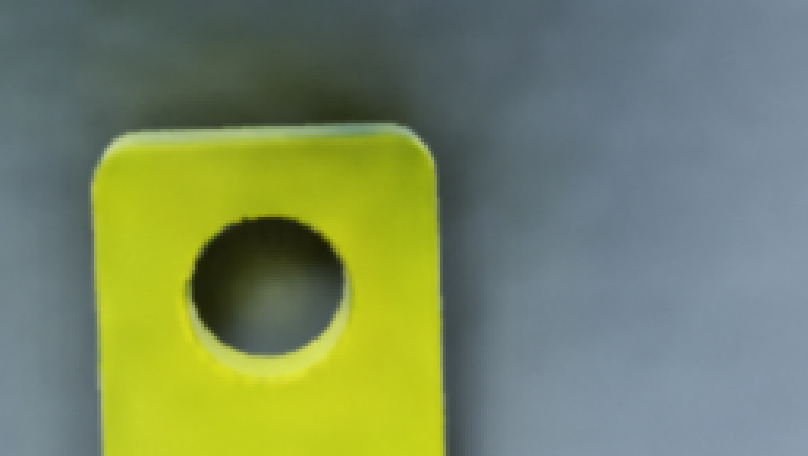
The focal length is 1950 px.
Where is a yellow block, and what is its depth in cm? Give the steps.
Pixel: (325, 400)
Edges: (100, 427), (442, 413)
Apparent size = √((442 - 100)² + (427 - 413)²) = 342 px
Actual size ≈ 2.6 cm
Distance = focal length · actual size / apparent size = 1950 · 2.6 / 342 = 14.8 cm
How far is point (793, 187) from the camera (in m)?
0.16
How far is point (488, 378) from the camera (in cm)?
15.6
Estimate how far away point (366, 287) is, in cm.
14.8
